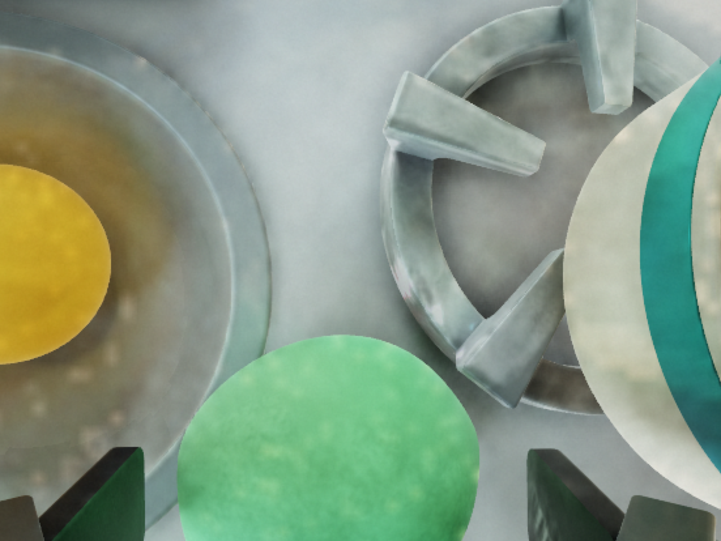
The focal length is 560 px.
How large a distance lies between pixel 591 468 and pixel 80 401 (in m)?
0.178

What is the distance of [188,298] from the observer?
0.206m

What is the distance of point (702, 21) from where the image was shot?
208 millimetres

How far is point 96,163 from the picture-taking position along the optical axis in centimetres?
20.6

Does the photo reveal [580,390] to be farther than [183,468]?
Yes

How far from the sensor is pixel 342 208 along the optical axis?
0.176 m

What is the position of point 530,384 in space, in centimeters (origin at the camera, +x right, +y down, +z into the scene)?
(5.0, 3.3, 16.7)

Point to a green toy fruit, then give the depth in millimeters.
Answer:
[327,515], 105 millimeters

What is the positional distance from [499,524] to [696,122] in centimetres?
12.5

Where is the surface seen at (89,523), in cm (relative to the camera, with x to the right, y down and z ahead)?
(-4.4, 4.1, 9.2)

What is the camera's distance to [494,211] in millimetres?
185

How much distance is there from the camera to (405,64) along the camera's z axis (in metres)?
0.186

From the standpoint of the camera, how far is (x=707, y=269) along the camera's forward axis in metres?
0.097

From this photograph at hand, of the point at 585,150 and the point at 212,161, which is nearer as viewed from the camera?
the point at 212,161

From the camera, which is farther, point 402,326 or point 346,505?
point 402,326

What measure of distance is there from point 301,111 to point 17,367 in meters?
0.144

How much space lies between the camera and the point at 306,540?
4.14 inches

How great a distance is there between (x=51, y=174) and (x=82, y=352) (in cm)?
6.9
